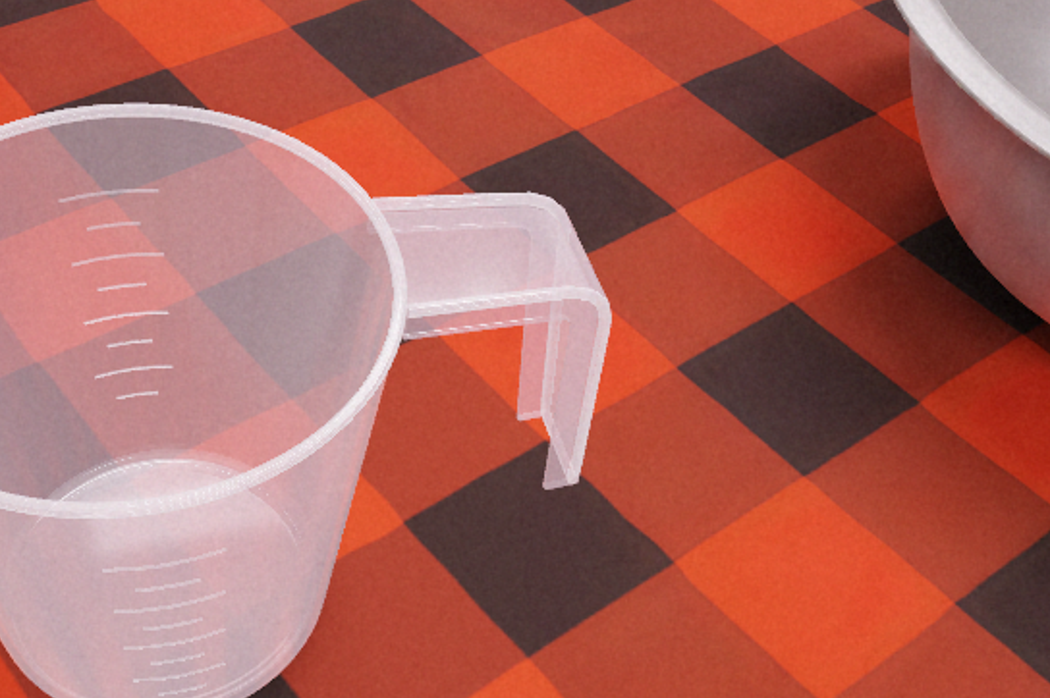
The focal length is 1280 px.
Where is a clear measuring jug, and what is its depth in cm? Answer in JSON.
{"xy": [122, 529], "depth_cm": 16.8}
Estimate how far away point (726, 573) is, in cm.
26.7
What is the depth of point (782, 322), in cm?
31.5
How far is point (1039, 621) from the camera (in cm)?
26.6
